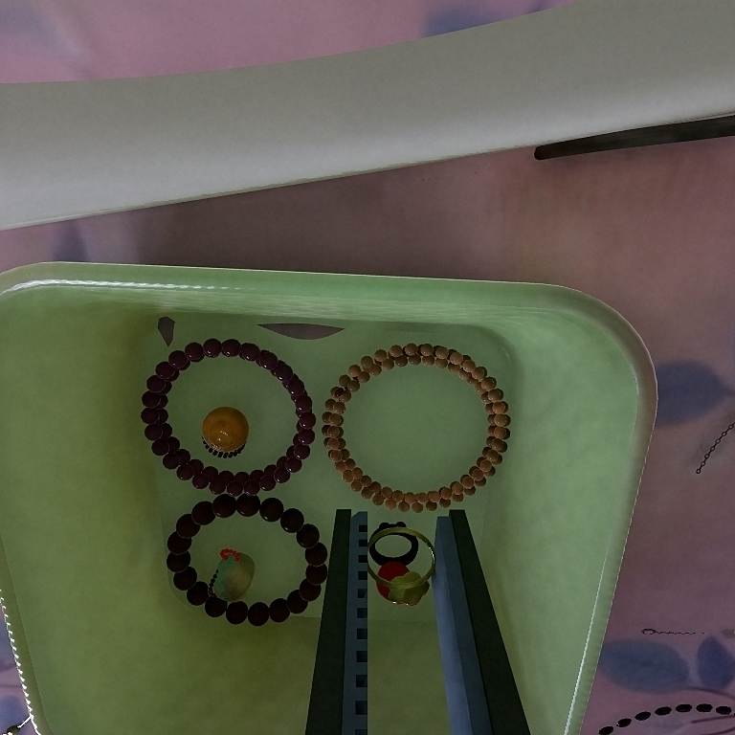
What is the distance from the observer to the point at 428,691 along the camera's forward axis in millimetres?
184

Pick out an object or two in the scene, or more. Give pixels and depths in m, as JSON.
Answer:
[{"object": "dark maroon bead bracelet", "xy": [186, 472], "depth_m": 0.169}, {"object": "dark brown bead bracelet", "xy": [251, 508], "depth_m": 0.175}, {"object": "light tan bead strand", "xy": [329, 441], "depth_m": 0.166}]

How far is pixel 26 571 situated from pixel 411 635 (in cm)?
14.3

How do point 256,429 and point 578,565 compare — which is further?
point 256,429

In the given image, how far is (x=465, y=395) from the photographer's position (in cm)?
17.1

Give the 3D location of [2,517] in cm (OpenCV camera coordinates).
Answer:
(-10.1, 4.2, 13.3)

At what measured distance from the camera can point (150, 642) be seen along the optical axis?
0.189 m

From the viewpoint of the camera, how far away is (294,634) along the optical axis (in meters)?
0.200

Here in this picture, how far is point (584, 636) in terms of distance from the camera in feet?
0.461

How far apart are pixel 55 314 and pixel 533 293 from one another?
12.4cm

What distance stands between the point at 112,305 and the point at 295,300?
6.1cm

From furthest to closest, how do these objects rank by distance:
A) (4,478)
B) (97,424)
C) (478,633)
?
1. (97,424)
2. (4,478)
3. (478,633)

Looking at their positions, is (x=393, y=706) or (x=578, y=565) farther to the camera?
(x=393, y=706)

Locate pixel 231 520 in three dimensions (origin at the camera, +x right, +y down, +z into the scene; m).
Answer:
(-0.054, 0.060, 0.189)

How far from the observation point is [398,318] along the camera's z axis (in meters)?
0.149

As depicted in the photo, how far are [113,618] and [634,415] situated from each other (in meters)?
0.187

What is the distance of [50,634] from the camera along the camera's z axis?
15.2 centimetres

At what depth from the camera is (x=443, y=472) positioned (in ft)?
0.592
